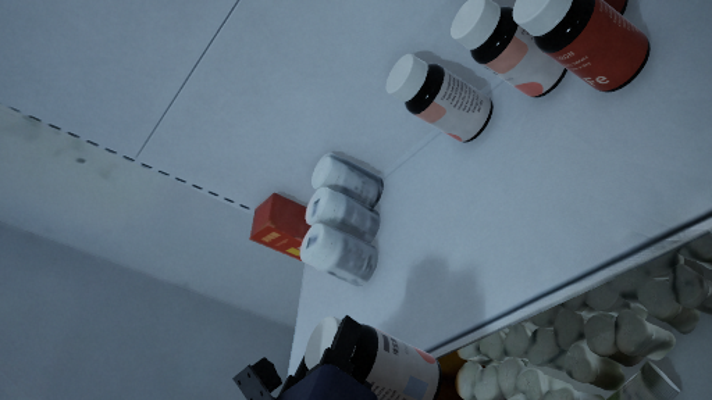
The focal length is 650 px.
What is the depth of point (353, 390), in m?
0.434
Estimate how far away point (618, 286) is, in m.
0.867
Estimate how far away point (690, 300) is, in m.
0.775
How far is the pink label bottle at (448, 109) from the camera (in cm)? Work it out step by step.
Real size ~ 5.9 cm
Edges: (437, 129), (465, 80)
Size in the image = sqrt((465 - 437)**2 + (129 - 80)**2) = 56 px
Depth = focal length * real size / size in the image = 650 * 5.9 / 56 = 68.5 cm
